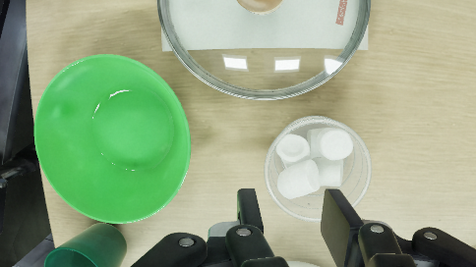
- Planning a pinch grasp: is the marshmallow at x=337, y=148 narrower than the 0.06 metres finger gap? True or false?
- True
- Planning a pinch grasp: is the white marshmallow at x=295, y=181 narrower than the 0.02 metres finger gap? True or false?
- False
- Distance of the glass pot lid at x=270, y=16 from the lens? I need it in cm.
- Around 26.7 centimetres
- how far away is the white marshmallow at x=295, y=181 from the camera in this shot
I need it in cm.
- Around 33.5 centimetres
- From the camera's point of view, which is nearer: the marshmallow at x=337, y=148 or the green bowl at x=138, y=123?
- The marshmallow
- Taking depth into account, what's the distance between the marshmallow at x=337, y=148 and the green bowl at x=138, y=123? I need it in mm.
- Around 202 millimetres
